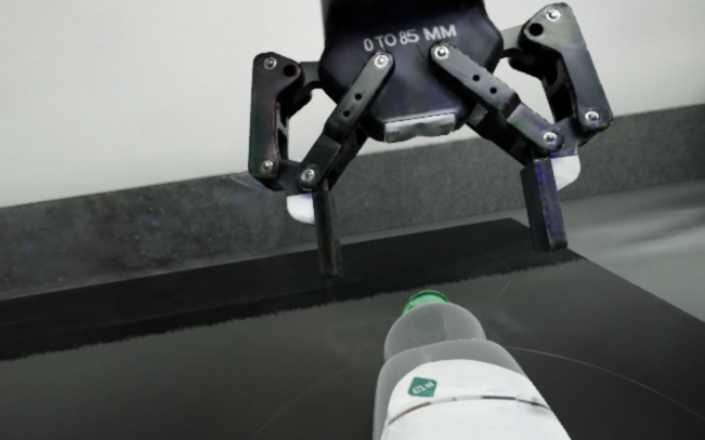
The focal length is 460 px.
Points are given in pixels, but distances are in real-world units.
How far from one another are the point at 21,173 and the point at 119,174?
11.1cm

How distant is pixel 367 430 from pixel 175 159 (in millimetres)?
428

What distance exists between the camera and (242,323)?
1.222ft

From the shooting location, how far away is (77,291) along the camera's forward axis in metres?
0.496

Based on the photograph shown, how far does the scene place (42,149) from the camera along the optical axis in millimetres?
533

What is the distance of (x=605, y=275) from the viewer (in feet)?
1.227

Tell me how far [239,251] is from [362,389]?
0.336 m

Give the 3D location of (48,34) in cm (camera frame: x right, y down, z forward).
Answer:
(-34.0, -20.8, 50.3)

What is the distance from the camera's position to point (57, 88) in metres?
0.518

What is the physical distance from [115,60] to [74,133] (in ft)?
0.328

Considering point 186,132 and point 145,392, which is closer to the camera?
point 145,392

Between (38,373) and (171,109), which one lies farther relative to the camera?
(171,109)

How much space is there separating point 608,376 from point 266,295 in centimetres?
27.3

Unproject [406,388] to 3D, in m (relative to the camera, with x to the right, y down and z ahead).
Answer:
(0.021, 0.067, 0.185)

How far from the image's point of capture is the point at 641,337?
0.287m

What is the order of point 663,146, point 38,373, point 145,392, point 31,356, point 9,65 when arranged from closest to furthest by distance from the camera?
point 145,392, point 38,373, point 31,356, point 9,65, point 663,146

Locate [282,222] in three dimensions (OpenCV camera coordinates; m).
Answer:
(-0.087, 0.002, 0.566)

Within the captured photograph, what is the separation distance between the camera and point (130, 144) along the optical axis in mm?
544

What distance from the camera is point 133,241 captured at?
0.548m

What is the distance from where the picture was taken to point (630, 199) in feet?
1.896

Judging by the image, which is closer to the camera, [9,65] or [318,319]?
[318,319]

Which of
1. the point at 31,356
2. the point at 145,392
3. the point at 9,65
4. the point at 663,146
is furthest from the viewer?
the point at 663,146

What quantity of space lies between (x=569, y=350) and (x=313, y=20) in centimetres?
44.1
